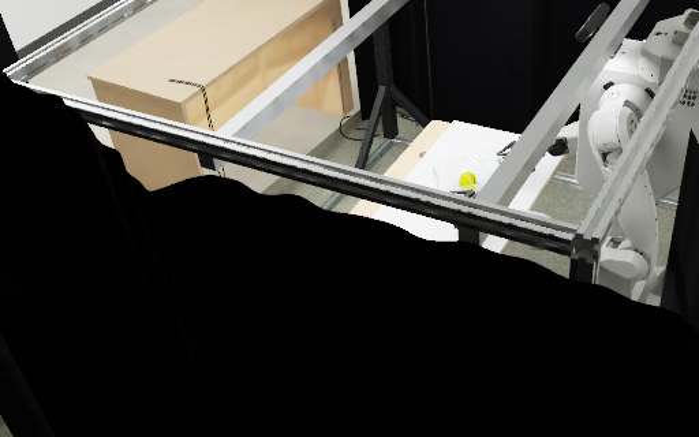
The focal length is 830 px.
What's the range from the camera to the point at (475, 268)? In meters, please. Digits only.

1.33

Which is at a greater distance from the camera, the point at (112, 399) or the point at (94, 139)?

point at (112, 399)

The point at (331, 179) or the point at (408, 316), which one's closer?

point at (408, 316)

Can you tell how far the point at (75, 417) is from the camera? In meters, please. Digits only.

3.09

